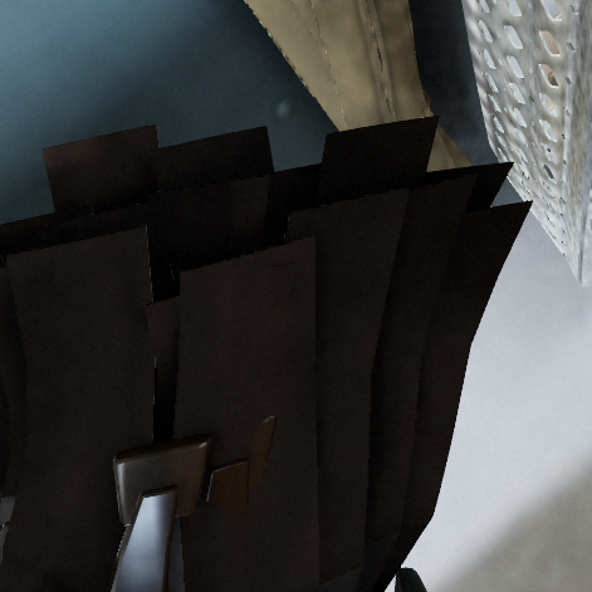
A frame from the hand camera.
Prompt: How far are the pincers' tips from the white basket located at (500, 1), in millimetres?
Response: I'd put it at 157 mm.

